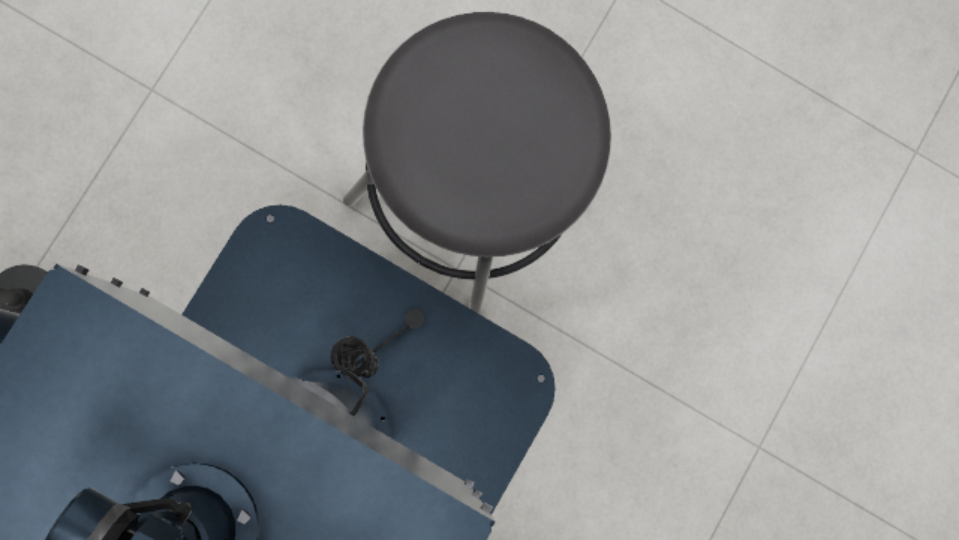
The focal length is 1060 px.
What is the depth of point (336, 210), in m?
1.793
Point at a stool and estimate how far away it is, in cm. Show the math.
Pixel: (457, 110)
Opposite edges: (383, 63), (575, 222)
Apparent size = sqrt((575 - 383)**2 + (222 - 63)**2) = 249 px
Physical size ~ 32.0 cm
Distance from the camera = focal length * physical size / apparent size = 1060 * 32.0 / 249 = 136.2 cm
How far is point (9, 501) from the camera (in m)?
0.544
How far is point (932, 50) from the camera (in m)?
1.906
